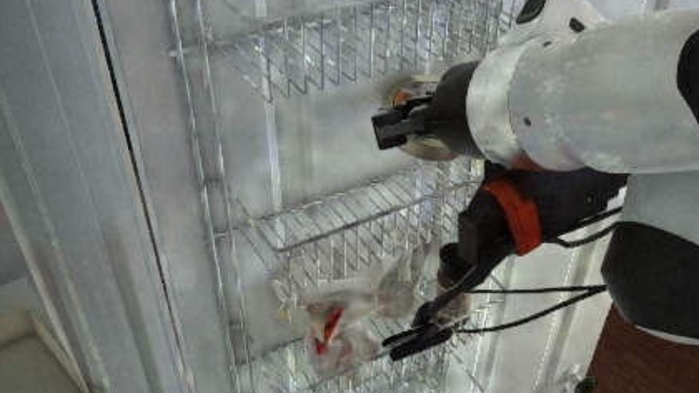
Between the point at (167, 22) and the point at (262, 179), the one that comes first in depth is the point at (167, 22).
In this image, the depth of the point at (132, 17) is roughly 50.5 centimetres.
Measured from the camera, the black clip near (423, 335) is 69.5 centimetres away.
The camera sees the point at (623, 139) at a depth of 33.3 centimetres.
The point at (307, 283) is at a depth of 71.3 centimetres.
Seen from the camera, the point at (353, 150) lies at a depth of 68.9 centimetres.
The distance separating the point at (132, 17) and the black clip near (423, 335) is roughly 41.1 centimetres.
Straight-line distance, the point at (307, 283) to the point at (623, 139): 43.9 centimetres.
